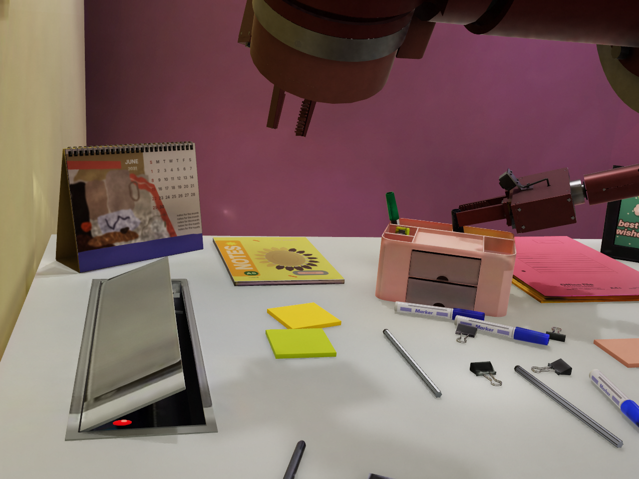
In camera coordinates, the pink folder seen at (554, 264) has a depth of 130.2 cm.
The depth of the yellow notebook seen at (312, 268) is 119.1 cm.
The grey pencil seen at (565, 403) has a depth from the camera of 80.1 cm.
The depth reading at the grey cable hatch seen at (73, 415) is 70.9 cm.
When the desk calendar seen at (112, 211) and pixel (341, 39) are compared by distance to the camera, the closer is pixel (341, 39).
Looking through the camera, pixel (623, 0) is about 37.6 cm away.
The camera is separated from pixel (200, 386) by 78.6 cm.
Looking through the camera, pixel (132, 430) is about 69.1 cm away.
